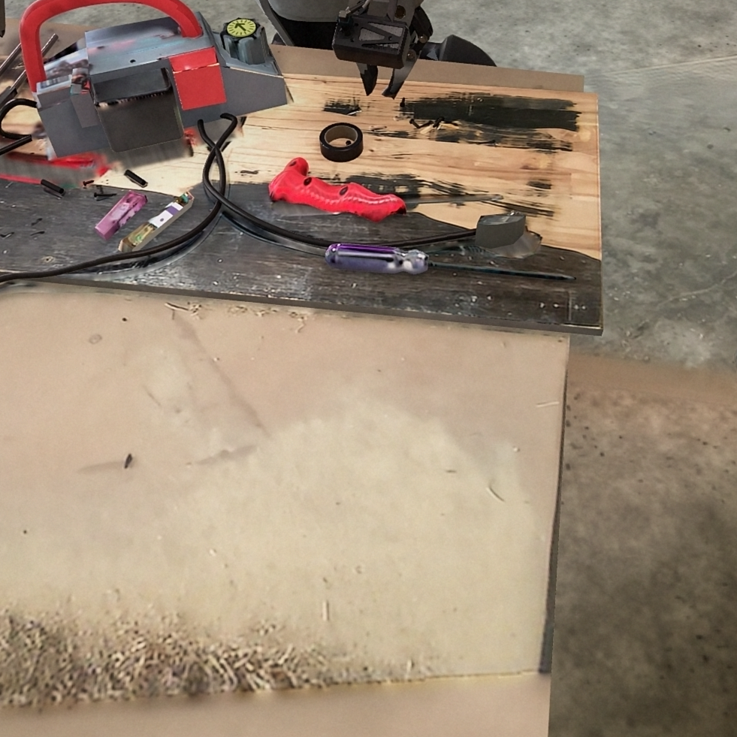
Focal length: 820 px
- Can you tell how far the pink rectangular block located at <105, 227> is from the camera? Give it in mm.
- 841 mm
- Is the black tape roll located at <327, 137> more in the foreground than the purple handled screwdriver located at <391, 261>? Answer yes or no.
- no
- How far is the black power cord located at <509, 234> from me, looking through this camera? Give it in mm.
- 810 mm
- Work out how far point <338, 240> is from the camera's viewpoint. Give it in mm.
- 834 mm
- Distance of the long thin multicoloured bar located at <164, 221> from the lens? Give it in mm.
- 846 mm
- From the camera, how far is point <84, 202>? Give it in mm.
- 880 mm
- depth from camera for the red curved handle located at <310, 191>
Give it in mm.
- 857 mm
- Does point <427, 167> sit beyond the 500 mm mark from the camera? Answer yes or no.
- yes
